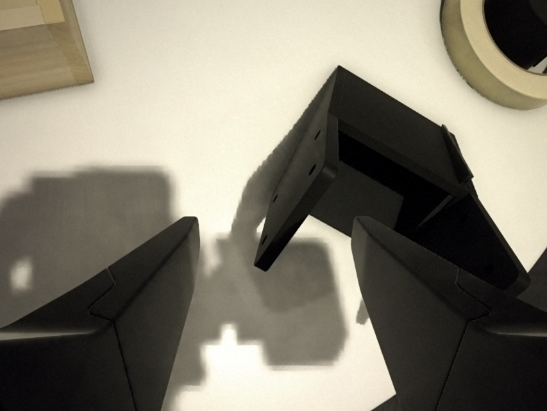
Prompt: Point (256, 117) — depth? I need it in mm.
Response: 215 millimetres or so.

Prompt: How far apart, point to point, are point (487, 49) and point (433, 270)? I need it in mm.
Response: Around 231 millimetres, point to point.

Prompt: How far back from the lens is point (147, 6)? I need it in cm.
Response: Around 20.9 centimetres.

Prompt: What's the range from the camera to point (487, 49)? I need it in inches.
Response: 9.5 inches.

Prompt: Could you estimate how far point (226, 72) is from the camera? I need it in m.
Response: 0.215 metres, roughly.

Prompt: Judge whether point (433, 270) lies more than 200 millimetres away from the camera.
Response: Nope

